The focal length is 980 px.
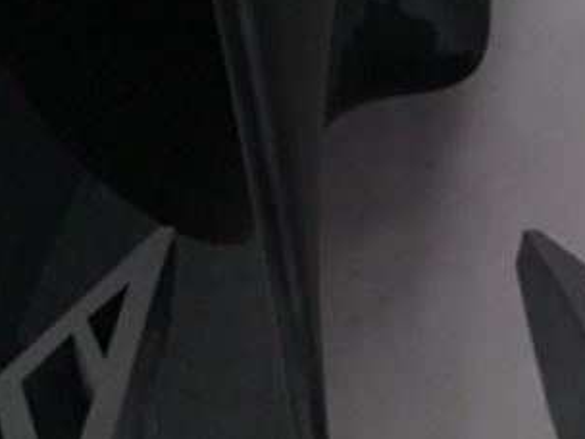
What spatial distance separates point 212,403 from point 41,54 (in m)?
0.120

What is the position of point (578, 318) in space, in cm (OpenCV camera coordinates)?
(2.3, 0.8, 8.0)

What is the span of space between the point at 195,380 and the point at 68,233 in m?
0.068

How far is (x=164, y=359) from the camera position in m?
0.202

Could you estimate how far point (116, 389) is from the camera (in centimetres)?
7.1

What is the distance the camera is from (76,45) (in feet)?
0.835

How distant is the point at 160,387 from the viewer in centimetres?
20.1

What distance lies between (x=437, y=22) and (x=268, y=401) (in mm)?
67

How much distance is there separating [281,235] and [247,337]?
0.107 metres

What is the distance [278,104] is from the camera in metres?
0.064

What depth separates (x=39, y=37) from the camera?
258mm

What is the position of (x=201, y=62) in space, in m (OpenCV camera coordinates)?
(-0.022, -0.038, 0.238)

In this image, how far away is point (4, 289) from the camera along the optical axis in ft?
0.824

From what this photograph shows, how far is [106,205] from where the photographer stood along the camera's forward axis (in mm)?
232

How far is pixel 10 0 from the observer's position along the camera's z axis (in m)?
0.261

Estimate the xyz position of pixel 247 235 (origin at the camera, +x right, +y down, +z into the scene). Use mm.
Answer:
(-8, 3, 181)
